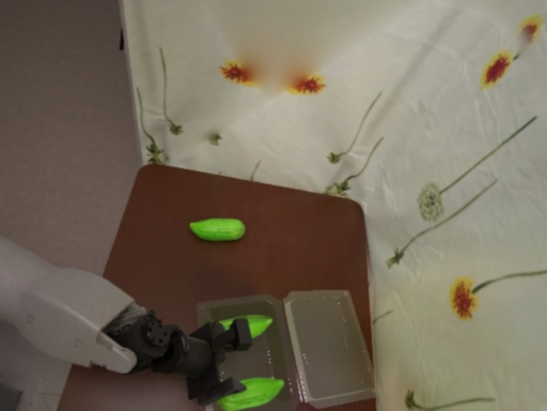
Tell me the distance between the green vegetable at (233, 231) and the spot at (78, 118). approx. 147.6 cm
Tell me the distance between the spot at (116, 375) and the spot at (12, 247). approx. 31.5 cm
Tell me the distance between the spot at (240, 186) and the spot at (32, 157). approx. 128.6 cm
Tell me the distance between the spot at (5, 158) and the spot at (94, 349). approx. 162.7 cm
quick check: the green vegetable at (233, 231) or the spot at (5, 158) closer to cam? the green vegetable at (233, 231)
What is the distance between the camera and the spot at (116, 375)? approx. 73.1 cm
